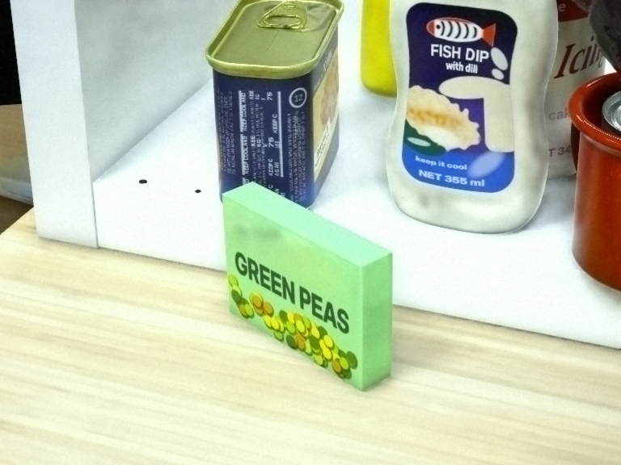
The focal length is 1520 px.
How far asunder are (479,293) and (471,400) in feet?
0.22

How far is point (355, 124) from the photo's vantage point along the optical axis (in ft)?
2.79

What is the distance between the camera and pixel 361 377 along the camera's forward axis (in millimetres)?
687

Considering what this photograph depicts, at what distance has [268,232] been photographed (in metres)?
0.70

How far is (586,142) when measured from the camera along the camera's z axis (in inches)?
26.63

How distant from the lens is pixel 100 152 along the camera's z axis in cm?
79.4

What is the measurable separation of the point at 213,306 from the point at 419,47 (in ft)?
0.55

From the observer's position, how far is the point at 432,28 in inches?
27.53

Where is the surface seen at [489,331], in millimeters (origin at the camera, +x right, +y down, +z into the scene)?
(87, 48, 736)

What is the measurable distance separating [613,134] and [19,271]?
31.6cm

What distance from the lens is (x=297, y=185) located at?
748mm

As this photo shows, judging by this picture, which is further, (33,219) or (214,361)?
(33,219)

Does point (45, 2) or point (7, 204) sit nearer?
point (45, 2)

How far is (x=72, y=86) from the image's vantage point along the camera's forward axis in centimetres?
76.5

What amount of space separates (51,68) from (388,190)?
0.18 meters

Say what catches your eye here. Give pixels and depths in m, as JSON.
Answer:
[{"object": "white sauce bottle", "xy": [479, 121], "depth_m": 0.713}]

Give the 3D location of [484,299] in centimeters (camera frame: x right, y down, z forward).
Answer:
(8.4, 3.3, 73.4)

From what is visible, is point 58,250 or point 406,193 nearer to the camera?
point 406,193
